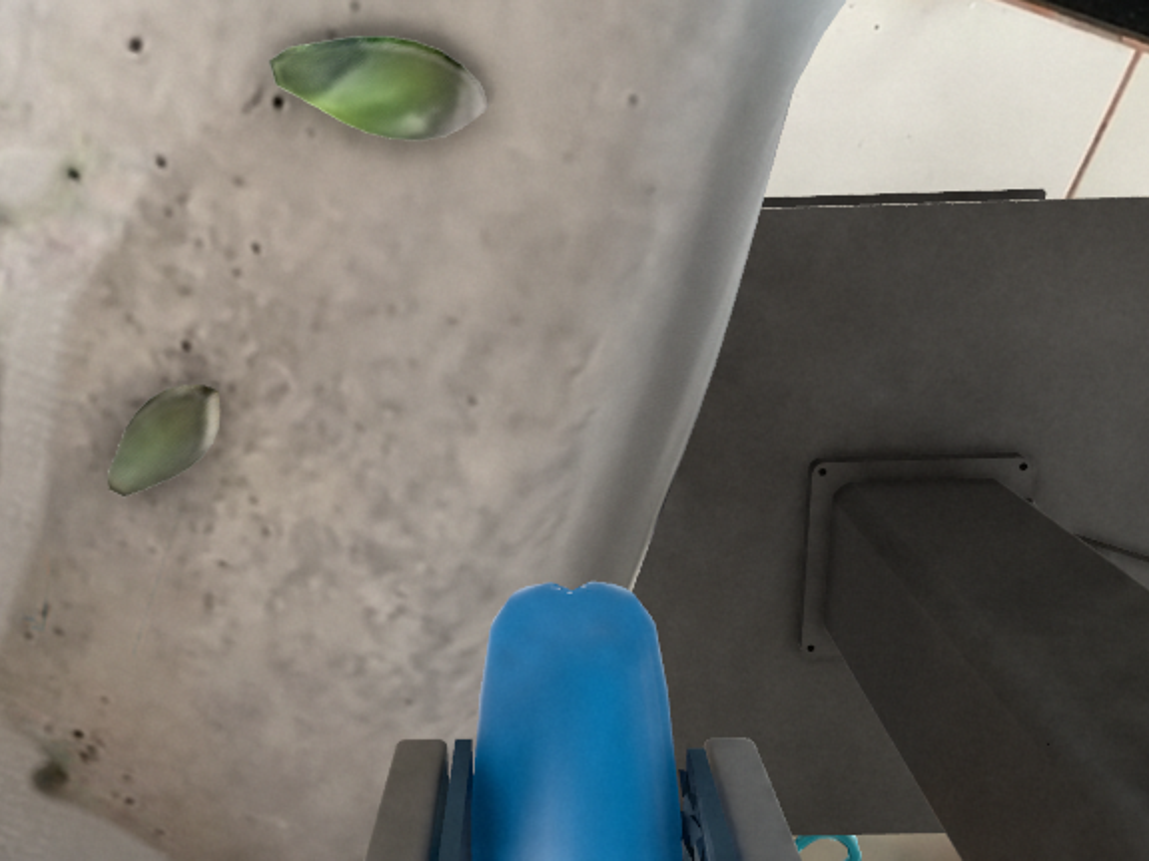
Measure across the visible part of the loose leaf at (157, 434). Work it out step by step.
Physical size ~ 1.5 cm
Edge pixels: (135, 412), (191, 468)
Size in pixels = sqrt((191 - 135)**2 + (468 - 412)**2) = 79 px
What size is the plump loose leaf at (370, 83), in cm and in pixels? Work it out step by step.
Physical size ~ 3.8 cm
Edge pixels: (269, 65), (488, 105)
Size in pixels = sqrt((488 - 269)**2 + (105 - 65)**2) = 223 px
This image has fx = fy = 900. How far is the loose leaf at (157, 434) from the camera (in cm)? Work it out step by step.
Distance from the camera = focal length * physical size / size in pixels = 900 * 1.5 / 79 = 17.1 cm
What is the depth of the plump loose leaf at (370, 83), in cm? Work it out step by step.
Distance from the camera = focal length * physical size / size in pixels = 900 * 3.8 / 223 = 15.3 cm
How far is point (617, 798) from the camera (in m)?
0.098
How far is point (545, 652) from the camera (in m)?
0.095
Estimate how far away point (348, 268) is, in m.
0.168
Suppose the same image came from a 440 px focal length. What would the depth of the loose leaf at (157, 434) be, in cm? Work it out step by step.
Distance from the camera = focal length * physical size / size in pixels = 440 * 1.5 / 79 = 8.4 cm
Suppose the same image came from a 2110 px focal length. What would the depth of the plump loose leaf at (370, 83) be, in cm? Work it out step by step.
Distance from the camera = focal length * physical size / size in pixels = 2110 * 3.8 / 223 = 36.0 cm
